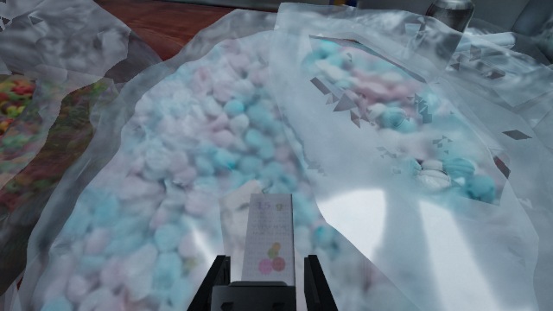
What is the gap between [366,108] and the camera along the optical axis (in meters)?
0.286

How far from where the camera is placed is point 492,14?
2.555ft

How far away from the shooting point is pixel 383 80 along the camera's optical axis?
0.303 meters

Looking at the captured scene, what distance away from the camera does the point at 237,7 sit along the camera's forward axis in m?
1.059

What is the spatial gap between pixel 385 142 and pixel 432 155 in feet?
0.193

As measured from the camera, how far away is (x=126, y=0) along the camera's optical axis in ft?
3.854

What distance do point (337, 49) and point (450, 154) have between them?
8.05 inches

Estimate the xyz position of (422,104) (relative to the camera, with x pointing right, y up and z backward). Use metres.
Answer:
(0.172, 0.061, -0.264)

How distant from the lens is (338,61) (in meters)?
0.319

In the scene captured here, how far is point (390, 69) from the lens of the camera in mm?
298

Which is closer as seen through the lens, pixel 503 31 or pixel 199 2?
pixel 503 31

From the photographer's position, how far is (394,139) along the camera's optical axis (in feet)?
0.774

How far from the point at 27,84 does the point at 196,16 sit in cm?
72.3

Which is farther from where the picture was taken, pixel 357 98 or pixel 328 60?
pixel 328 60

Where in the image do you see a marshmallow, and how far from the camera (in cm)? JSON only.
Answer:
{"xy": [445, 179], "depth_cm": 21.2}

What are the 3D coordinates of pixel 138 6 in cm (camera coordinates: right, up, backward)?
(-67.5, 73.0, -109.1)

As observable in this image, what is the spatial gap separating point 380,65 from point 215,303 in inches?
13.24

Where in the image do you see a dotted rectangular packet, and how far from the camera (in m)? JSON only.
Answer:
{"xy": [277, 230], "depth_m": 0.213}

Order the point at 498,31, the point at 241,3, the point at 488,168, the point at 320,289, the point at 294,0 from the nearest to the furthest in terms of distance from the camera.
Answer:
the point at 320,289 < the point at 488,168 < the point at 498,31 < the point at 294,0 < the point at 241,3
